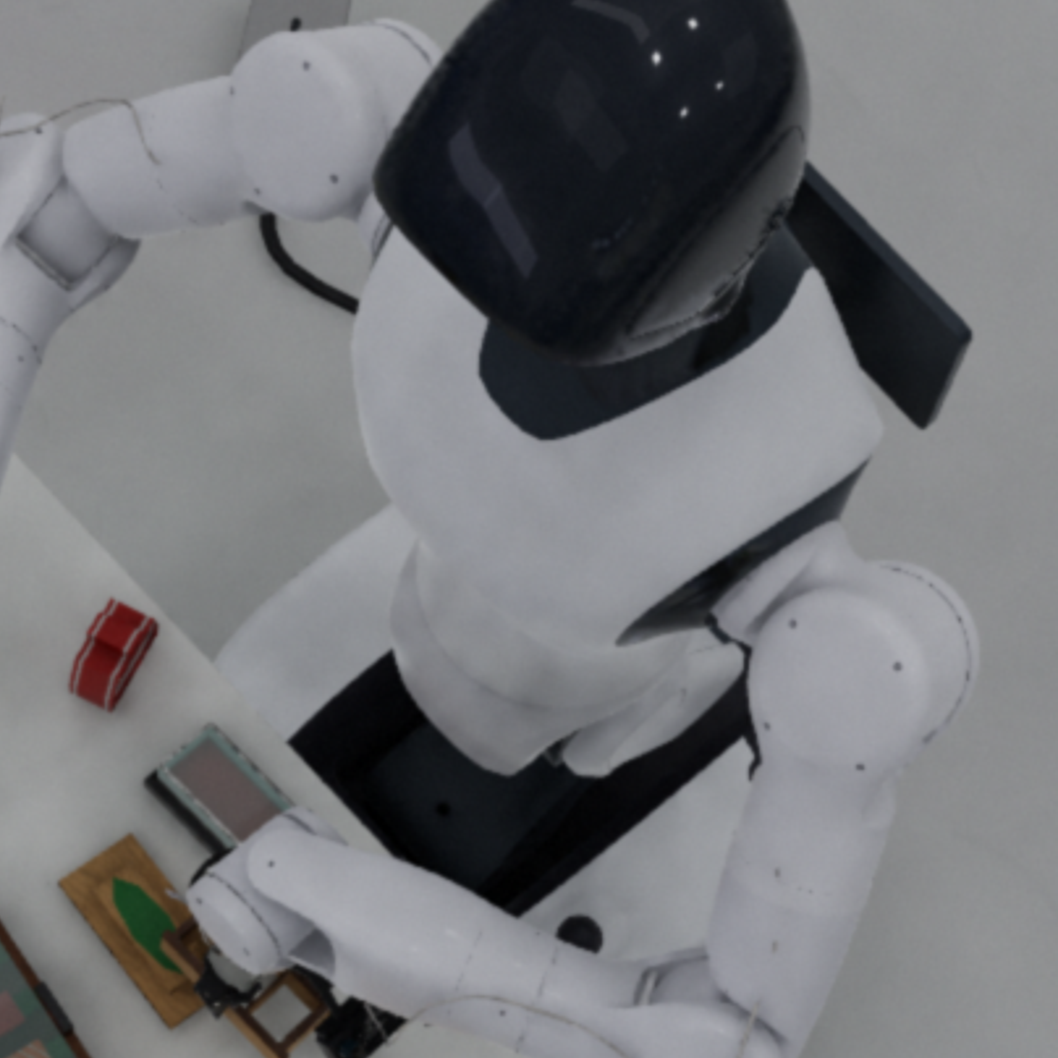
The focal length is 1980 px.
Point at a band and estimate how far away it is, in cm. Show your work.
Pixel: (103, 679)
Edge pixels: (87, 701), (133, 610)
Apparent size = sqrt((133 - 87)**2 + (701 - 610)**2) = 102 px
True size ~ 8.7 cm
Depth = focal length * true size / apparent size = 1980 * 8.7 / 102 = 168.9 cm
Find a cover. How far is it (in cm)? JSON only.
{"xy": [226, 784], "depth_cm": 165.2}
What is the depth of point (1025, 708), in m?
2.731
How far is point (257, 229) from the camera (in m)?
2.691
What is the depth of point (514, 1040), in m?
1.314
